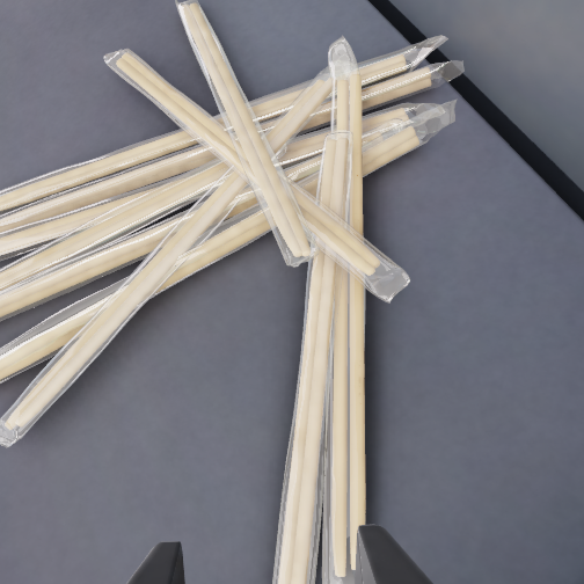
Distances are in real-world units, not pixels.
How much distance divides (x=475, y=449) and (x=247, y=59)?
0.840ft

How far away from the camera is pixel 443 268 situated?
1.215ft

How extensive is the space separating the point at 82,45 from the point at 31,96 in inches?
1.78

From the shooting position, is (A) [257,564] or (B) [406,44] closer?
(A) [257,564]

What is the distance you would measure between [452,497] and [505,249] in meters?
0.110

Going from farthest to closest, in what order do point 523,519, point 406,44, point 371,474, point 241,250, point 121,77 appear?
point 121,77 → point 406,44 → point 241,250 → point 371,474 → point 523,519

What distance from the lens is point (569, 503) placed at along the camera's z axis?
304mm

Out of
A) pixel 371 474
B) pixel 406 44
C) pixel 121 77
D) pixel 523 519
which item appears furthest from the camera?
pixel 121 77

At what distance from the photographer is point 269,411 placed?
1.157 ft

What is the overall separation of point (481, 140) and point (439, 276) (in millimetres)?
75

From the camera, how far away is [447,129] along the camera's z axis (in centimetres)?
41.3

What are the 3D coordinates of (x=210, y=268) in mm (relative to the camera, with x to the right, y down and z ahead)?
(-38, -11, 402)

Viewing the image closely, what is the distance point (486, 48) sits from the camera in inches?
15.54

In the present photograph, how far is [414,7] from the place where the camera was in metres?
0.451

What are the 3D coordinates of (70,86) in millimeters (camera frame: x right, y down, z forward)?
(-128, -119, 504)

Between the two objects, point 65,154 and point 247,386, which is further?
point 65,154

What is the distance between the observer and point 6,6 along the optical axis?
569 mm

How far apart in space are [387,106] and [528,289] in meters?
0.127

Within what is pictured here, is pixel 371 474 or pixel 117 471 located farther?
pixel 117 471

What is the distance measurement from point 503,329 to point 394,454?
0.218ft

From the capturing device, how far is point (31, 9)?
1.833 feet

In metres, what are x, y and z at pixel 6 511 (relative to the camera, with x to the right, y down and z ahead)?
(-0.118, 0.091, 0.357)

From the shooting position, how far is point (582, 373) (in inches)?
12.96
